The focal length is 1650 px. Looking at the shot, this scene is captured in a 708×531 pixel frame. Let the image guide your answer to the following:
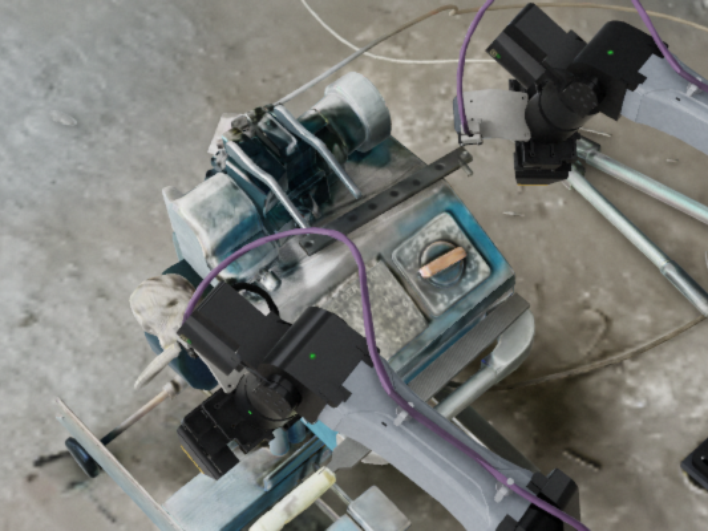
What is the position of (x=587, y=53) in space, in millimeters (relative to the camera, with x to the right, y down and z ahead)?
(223, -202, 1567)

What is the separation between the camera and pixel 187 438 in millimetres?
1504

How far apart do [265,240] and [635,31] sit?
42.5 cm

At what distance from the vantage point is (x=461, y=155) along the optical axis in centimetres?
190.1

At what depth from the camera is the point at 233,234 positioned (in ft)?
5.779

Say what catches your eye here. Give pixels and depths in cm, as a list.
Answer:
- grey flat bar [440, 171]: 189.0 cm
- bolt cutter [654, 186]: 293.0 cm
- cable [581, 369]: 274.1 cm

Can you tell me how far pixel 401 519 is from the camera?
8.041 ft

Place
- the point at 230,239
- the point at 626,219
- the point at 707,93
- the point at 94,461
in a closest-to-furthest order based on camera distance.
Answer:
the point at 707,93, the point at 230,239, the point at 94,461, the point at 626,219

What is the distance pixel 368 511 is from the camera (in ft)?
8.074

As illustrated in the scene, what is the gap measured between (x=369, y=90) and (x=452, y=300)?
0.255 metres

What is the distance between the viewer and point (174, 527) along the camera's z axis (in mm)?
2445

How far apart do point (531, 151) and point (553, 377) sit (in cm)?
105.9

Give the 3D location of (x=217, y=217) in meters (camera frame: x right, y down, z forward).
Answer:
(-0.145, -0.052, 1.750)

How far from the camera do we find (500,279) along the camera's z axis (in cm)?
189.0

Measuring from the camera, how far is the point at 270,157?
177.1cm

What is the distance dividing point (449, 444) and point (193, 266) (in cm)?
59.0

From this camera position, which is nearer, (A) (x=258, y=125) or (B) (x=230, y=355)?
(B) (x=230, y=355)

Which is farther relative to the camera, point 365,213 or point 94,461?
point 94,461
